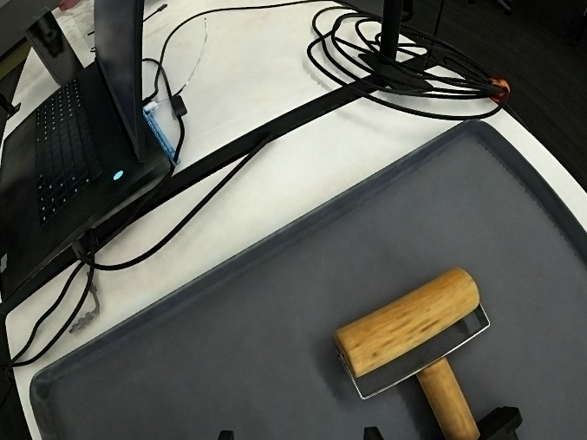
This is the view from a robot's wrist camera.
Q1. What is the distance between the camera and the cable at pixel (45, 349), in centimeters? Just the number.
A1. 23.8

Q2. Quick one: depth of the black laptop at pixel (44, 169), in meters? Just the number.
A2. 0.329

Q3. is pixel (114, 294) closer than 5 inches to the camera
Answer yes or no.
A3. No

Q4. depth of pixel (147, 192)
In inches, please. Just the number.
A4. 12.4

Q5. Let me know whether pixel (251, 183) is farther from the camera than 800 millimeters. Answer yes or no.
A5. No

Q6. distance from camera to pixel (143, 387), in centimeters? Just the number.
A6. 22.8

